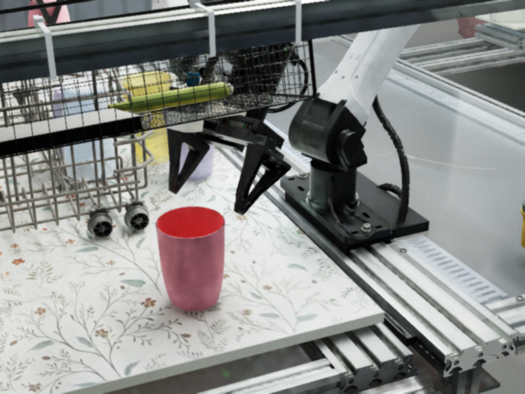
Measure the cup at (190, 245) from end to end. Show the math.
True size ~ 12.1 cm
Edge pixels: (190, 206), (190, 311)
Apparent size = 311 - 206 = 105 px
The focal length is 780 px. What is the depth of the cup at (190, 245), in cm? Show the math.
Depth = focal length * true size / apparent size = 780 * 12.1 / 105 = 89.9 cm
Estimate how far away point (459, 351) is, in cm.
82.3
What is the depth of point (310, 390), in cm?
82.3
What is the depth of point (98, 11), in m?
1.800
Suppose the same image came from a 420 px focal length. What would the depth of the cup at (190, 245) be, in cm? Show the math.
Depth = focal length * true size / apparent size = 420 * 12.1 / 105 = 48.4 cm
